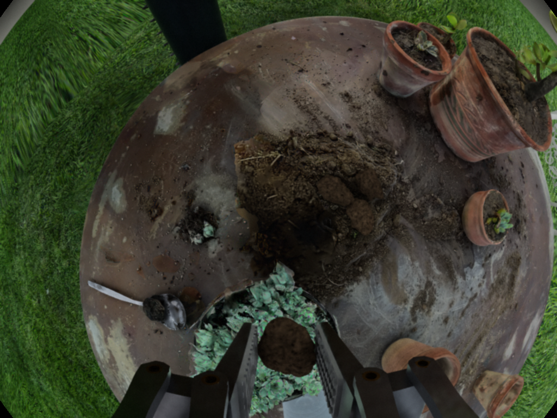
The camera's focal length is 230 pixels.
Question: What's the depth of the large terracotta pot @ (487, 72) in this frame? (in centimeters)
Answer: around 17.3 centimeters

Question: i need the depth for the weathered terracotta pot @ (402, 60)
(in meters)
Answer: around 0.237 meters

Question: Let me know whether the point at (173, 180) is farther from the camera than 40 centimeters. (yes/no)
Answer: no

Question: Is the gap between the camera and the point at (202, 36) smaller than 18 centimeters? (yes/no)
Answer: no

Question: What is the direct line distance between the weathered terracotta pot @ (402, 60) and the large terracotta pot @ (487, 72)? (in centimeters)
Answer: around 12.1 centimeters

